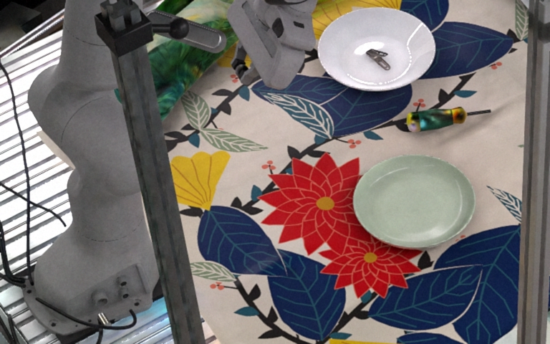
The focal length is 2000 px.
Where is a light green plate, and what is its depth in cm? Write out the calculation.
Location: (407, 184)
Edges: (353, 201), (475, 201)
Span in the image = 475 - 353 = 122 px
Physical span ~ 19.7 cm
Depth = focal length * physical span / span in the image = 2000 * 19.7 / 122 = 323.0 cm
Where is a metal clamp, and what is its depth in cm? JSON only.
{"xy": [374, 55], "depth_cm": 345.7}
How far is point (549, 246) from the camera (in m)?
2.630
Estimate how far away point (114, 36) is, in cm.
201.8
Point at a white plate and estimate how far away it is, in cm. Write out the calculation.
Location: (362, 35)
Edges: (317, 49), (435, 49)
Span in the image = 435 - 317 = 118 px
Physical span ~ 20.2 cm
Depth = focal length * physical span / span in the image = 2000 * 20.2 / 118 = 342.4 cm
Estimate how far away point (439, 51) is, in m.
3.486
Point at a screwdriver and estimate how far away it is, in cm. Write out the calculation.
Location: (417, 122)
Edges: (406, 123), (491, 111)
Span in the image = sqrt((491 - 406)**2 + (123 - 111)**2) = 86 px
Physical span ~ 14.5 cm
Depth = focal length * physical span / span in the image = 2000 * 14.5 / 86 = 337.2 cm
